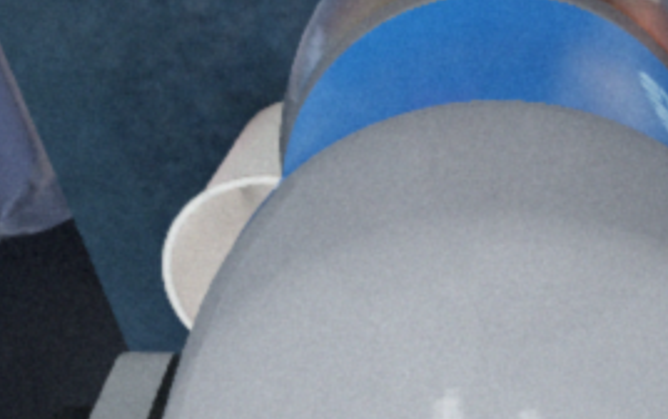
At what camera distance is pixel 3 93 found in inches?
25.79

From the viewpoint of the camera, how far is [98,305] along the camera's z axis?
71.4 cm

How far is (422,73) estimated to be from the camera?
0.442 ft

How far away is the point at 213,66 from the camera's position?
47.2 cm

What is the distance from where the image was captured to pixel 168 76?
0.48 metres

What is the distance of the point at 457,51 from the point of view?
0.14m

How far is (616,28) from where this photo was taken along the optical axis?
15.5 cm
